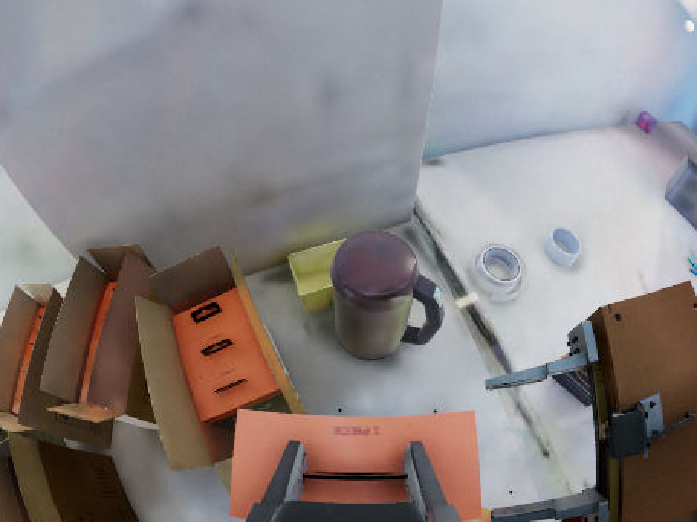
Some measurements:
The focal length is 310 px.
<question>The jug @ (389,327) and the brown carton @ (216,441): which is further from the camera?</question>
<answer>The jug</answer>
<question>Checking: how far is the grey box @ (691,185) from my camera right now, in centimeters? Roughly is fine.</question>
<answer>About 66 centimeters</answer>
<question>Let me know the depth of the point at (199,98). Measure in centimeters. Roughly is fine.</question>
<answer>About 34 centimeters</answer>
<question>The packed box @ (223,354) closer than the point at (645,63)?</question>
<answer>Yes</answer>
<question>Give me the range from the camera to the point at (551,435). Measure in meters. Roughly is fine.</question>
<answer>About 0.43 meters</answer>
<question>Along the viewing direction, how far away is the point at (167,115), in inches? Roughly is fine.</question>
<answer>About 13 inches</answer>
